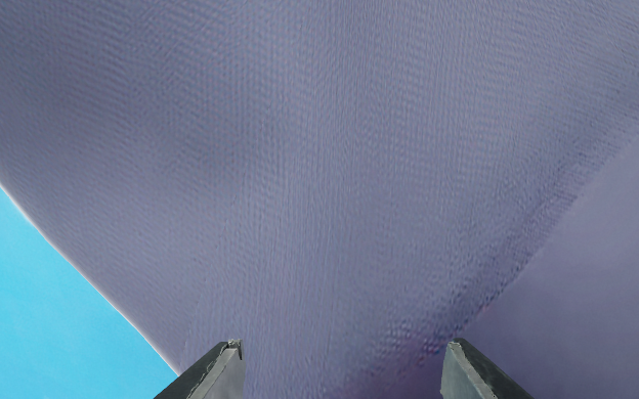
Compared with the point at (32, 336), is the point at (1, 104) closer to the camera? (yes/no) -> Yes.
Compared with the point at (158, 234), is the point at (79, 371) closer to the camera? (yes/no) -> No.
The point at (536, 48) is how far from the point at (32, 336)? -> ~977 millimetres
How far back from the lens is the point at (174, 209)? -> It's about 167 millimetres away.
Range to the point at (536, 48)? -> Estimated at 166 millimetres.
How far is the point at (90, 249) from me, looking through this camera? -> Close to 180 millimetres.
